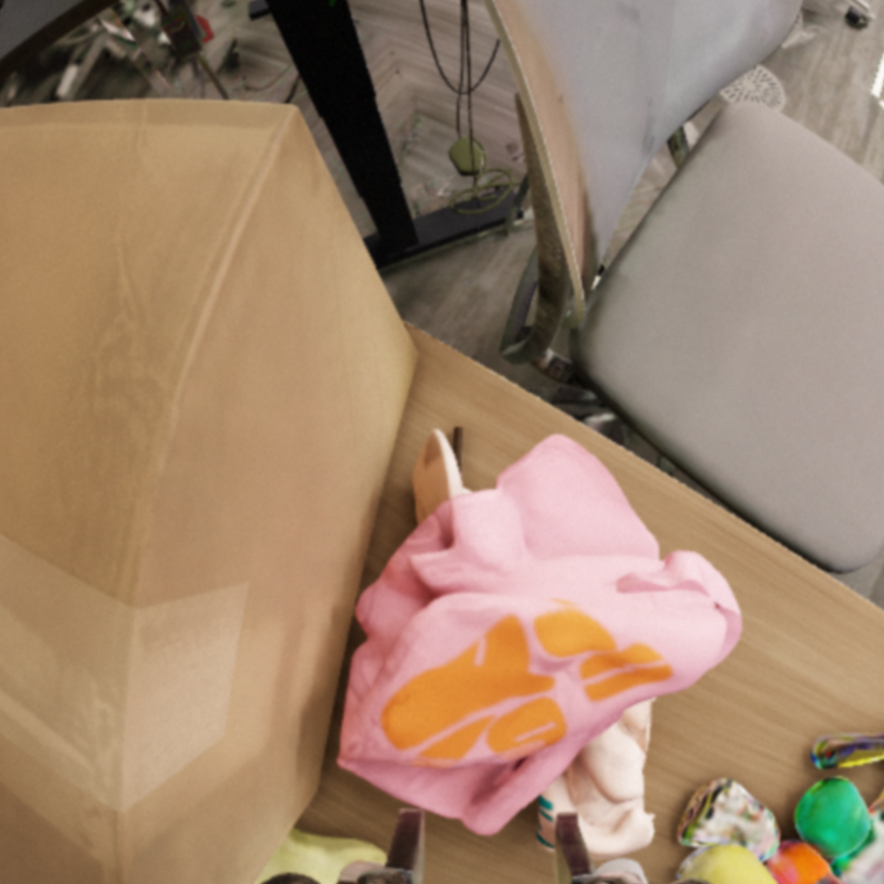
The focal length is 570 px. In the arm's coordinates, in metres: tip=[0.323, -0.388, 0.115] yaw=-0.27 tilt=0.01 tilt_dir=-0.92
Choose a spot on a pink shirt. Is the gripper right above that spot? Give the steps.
Pink shirt: pixel (582, 626)
Going straight down, the gripper lands at: (494, 738)
Gap right in the picture ≈ 0.037 m
Gap up in the picture ≈ 0.055 m
Picture right, in the arm's axes = (cos(yaw), sin(yaw)) = (cos(-0.27), sin(-0.27)) = (0.964, -0.267)
Picture up, in the arm's axes = (-sin(yaw), cos(yaw)) = (0.267, 0.964)
Move = gap right * picture right + gap up * picture up = 0.037 * (0.964, -0.267) + 0.055 * (0.267, 0.964) = (0.050, 0.043) m
New position = tip + move = (0.323, -0.388) + (0.050, 0.043) = (0.373, -0.345) m
Distance to move = sqrt(0.050^2 + 0.043^2) = 0.066 m
Lined up (within 0.02 m)? 0.066 >= 0.02, so no
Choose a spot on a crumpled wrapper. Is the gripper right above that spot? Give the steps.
Crumpled wrapper: pixel (741, 816)
Going straight down, the gripper lands at: (494, 738)
Gap right in the picture ≈ 0.183 m
Gap up in the picture ≈ -0.135 m
Picture right, in the arm's axes = (cos(yaw), sin(yaw)) = (cos(-0.27), sin(-0.27)) = (0.964, -0.267)
Picture up, in the arm's axes = (-sin(yaw), cos(yaw)) = (0.267, 0.964)
Move = gap right * picture right + gap up * picture up = 0.183 * (0.964, -0.267) + (-0.135) * (0.267, 0.964) = (0.140, -0.179) m
New position = tip + move = (0.323, -0.388) + (0.140, -0.179) = (0.463, -0.567) m
Distance to move = sqrt(0.140^2 + (-0.179)^2) = 0.227 m
Lined up (within 0.02 m)? 0.227 >= 0.02, so no
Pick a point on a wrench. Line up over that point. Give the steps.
Wrench: pixel (850, 748)
Going straight down, the gripper lands at: (494, 738)
Gap right in the picture ≈ 0.272 m
Gap up in the picture ≈ -0.091 m
Picture right, in the arm's axes = (cos(yaw), sin(yaw)) = (cos(-0.27), sin(-0.27)) = (0.964, -0.267)
Picture up, in the arm's axes = (-sin(yaw), cos(yaw)) = (0.267, 0.964)
Move = gap right * picture right + gap up * picture up = 0.272 * (0.964, -0.267) + (-0.091) * (0.267, 0.964) = (0.238, -0.160) m
New position = tip + move = (0.323, -0.388) + (0.238, -0.160) = (0.561, -0.548) m
Distance to move = sqrt(0.238^2 + (-0.160)^2) = 0.287 m
Lined up before the move (within 0.02 m)? 0.287 >= 0.02, so no
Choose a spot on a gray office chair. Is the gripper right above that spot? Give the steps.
Gray office chair: pixel (616, 34)
Going straight down, the gripper lands at: (494, 738)
Gap right in the picture ≈ 0.071 m
Gap up in the picture ≈ 0.378 m
Picture right, in the arm's axes = (cos(yaw), sin(yaw)) = (cos(-0.27), sin(-0.27)) = (0.964, -0.267)
Picture up, in the arm's axes = (-sin(yaw), cos(yaw)) = (0.267, 0.964)
Move = gap right * picture right + gap up * picture up = 0.071 * (0.964, -0.267) + 0.378 * (0.267, 0.964) = (0.169, 0.345) m
New position = tip + move = (0.323, -0.388) + (0.169, 0.345) = (0.492, -0.043) m
Distance to move = sqrt(0.169^2 + 0.345^2) = 0.384 m
Lined up (within 0.02 m)? 0.384 >= 0.02, so no
